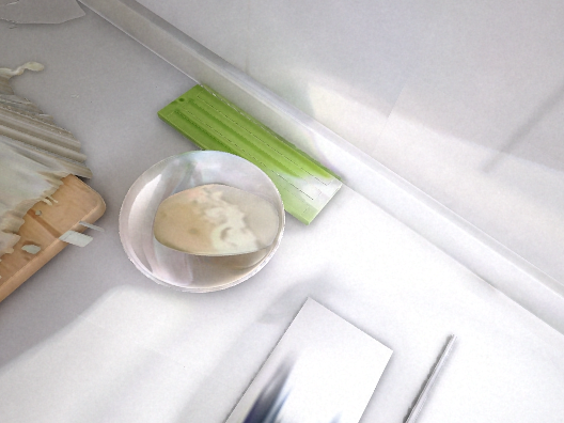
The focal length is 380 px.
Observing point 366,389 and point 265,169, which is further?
point 265,169

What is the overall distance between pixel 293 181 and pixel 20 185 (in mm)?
291

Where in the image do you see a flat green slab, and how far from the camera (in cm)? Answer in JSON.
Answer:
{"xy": [209, 124], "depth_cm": 49.3}

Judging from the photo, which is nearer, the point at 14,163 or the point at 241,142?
the point at 14,163

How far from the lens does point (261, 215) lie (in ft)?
1.237

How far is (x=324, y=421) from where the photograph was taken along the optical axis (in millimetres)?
343

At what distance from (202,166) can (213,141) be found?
6.8 cm

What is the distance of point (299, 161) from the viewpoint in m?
0.478

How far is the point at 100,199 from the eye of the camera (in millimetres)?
418

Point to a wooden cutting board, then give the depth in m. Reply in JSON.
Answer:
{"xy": [16, 266], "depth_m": 0.372}

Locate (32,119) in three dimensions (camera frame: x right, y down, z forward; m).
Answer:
(-0.283, -0.105, 0.437)

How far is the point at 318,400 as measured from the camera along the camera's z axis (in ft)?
1.155

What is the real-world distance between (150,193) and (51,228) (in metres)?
0.104

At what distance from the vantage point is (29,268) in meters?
0.376

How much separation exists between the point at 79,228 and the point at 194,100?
220mm

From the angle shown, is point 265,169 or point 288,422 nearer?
point 288,422

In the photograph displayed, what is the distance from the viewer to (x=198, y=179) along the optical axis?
431mm

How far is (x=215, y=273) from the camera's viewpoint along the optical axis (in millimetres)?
391

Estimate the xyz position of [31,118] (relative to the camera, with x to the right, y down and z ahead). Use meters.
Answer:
(-0.285, -0.106, 0.438)
